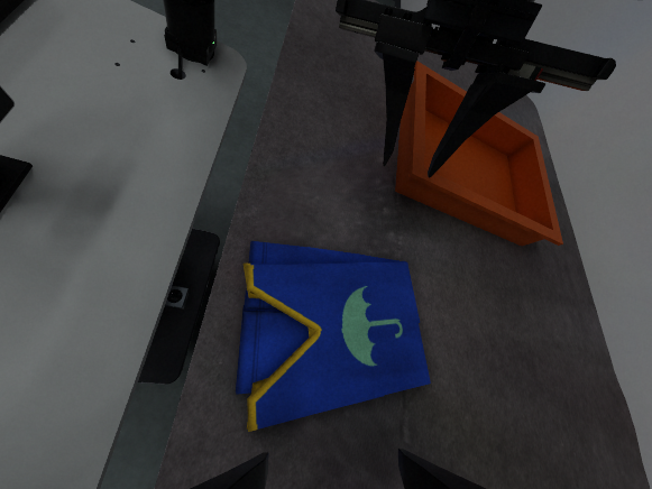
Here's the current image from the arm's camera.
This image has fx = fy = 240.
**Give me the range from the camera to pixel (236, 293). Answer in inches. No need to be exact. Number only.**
11

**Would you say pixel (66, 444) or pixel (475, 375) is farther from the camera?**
pixel (475, 375)

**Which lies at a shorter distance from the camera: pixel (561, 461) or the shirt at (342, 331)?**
shirt at (342, 331)

